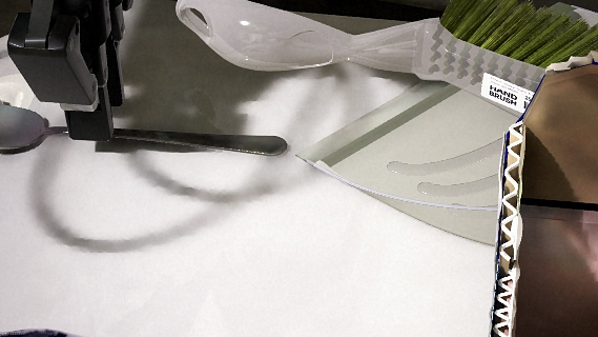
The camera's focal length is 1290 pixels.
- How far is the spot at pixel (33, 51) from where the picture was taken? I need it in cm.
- Approx. 55.3 cm
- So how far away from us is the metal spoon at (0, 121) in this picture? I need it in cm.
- Approx. 69.0 cm
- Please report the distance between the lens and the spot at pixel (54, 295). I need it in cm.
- Approx. 59.1 cm
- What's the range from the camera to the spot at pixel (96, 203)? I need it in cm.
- Approx. 63.8 cm
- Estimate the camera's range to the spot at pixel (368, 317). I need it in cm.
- Approx. 57.9 cm
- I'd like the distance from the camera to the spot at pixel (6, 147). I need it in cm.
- Approx. 66.8 cm
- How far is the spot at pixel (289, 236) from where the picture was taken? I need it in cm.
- Approx. 61.9 cm
